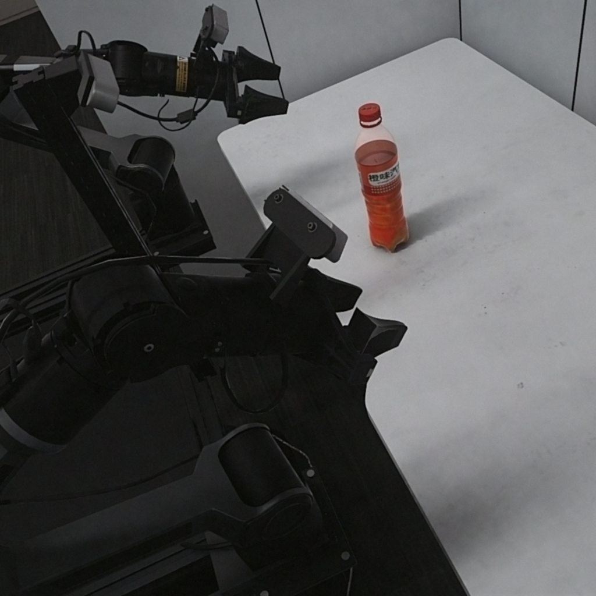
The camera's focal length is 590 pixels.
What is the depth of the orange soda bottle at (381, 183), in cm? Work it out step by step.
True size ≈ 6.1 cm
Opposite edges: (360, 188), (401, 180)
Size in pixels = √((401 - 360)² + (188 - 180)²) = 42 px
Depth = focal length · true size / size in pixels = 590 · 6.1 / 42 = 85.7 cm
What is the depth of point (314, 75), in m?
1.366
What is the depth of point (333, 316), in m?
0.433
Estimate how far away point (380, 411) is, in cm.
77.8
